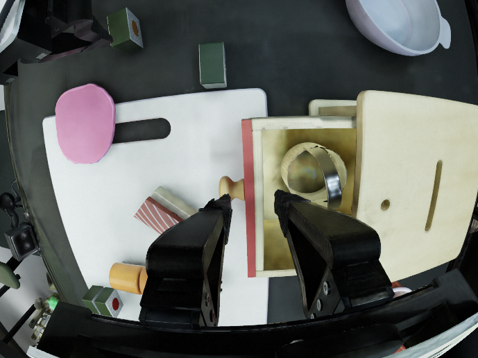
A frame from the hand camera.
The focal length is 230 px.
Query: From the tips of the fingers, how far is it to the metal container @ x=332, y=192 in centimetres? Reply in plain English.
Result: Something like 6.2 cm.
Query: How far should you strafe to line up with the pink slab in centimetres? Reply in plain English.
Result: Maybe 17.7 cm left.
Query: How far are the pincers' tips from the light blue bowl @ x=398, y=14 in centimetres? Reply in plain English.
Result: About 28.9 cm.
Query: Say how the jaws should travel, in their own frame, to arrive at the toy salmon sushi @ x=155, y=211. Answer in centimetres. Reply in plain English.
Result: Go 8.5 cm left, 5.2 cm down and 4.9 cm forward.
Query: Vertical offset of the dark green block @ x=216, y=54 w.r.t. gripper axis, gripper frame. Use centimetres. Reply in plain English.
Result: 8.5 cm up in the wrist view.
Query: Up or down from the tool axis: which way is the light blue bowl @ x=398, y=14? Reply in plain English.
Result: Shift up.
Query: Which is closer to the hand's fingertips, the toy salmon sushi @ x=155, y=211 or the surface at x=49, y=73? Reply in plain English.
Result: The toy salmon sushi @ x=155, y=211 — that one's closer.
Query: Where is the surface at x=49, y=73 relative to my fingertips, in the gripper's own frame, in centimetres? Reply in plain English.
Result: In the end effector's frame, the offset from the fingertips to the surface at x=49, y=73 is 24.4 cm left, 9.1 cm up and 12.9 cm forward.
